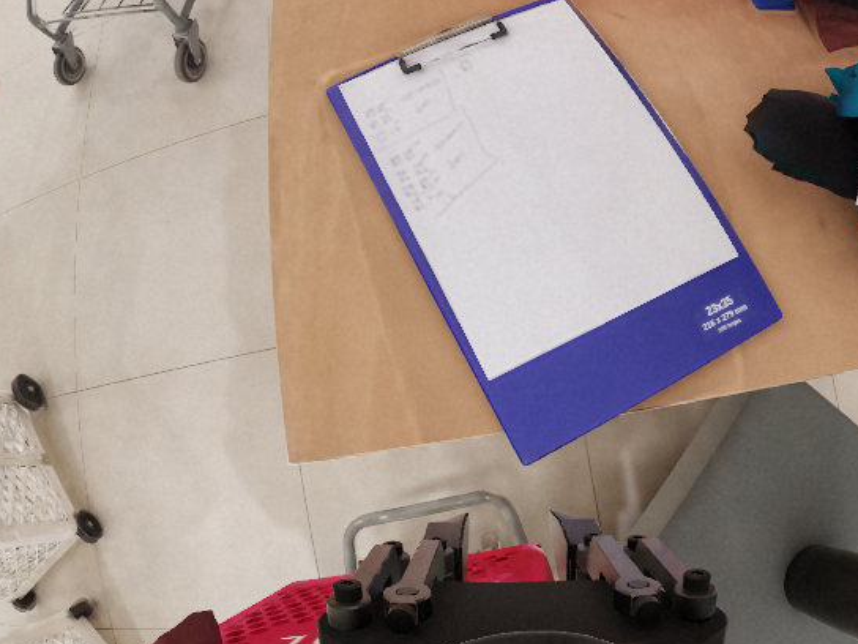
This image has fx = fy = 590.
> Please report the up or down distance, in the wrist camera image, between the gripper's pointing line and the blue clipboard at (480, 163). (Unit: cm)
21 up
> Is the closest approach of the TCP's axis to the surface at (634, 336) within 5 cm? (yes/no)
No.
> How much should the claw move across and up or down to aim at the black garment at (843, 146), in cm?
26 right, then 23 up
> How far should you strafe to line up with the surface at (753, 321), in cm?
19 right
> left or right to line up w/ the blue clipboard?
left
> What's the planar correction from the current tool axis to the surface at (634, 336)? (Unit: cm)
10 right, then 7 up
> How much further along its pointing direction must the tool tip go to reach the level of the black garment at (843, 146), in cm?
15
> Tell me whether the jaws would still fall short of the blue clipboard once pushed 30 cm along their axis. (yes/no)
No.
